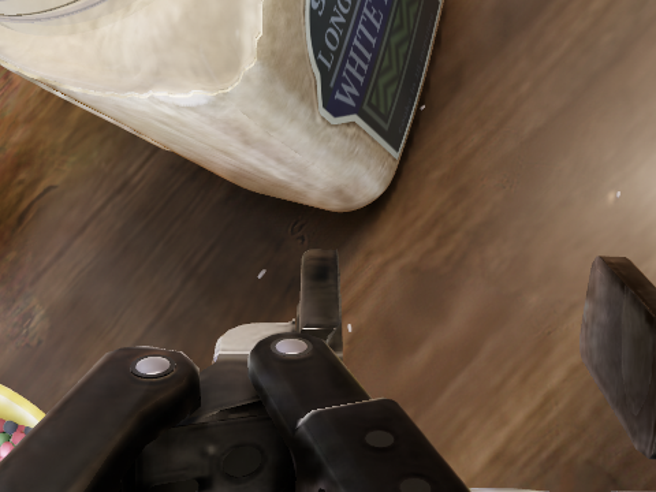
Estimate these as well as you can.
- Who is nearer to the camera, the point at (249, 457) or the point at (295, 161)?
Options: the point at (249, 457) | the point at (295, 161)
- the point at (249, 457)
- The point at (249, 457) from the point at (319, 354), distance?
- 0.017 m
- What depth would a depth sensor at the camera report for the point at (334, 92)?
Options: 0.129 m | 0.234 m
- 0.234 m
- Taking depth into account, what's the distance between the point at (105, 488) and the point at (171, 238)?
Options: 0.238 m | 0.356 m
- 0.238 m
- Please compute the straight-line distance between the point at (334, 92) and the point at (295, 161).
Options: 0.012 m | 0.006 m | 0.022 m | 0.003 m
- 0.022 m
